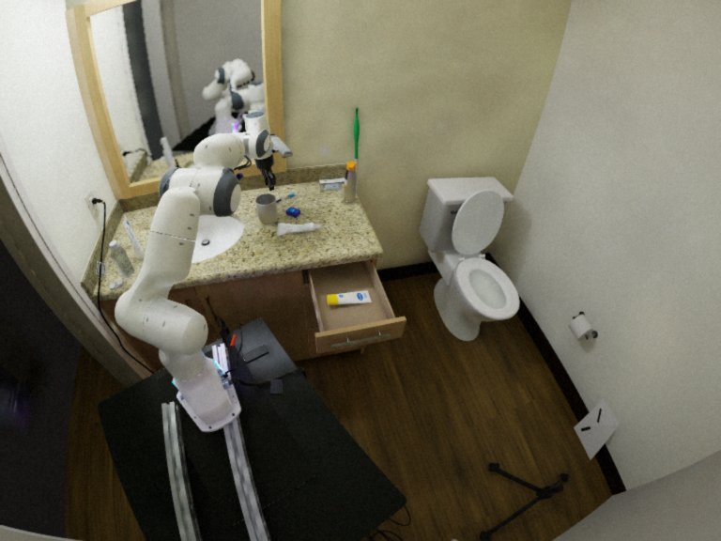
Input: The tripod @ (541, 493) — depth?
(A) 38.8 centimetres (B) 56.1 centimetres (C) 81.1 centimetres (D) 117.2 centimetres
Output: (D)
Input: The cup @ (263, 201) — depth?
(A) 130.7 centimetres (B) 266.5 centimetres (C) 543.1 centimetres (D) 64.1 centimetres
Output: (A)
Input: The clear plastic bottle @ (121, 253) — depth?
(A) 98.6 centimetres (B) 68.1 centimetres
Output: (A)
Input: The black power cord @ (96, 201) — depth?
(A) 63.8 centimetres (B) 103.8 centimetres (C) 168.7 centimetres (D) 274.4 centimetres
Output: (B)
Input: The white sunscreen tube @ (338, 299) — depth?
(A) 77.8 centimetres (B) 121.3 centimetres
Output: (B)
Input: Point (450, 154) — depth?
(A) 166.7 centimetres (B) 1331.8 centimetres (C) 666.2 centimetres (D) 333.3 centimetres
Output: (A)
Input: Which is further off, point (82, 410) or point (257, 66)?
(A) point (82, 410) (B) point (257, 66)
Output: (A)
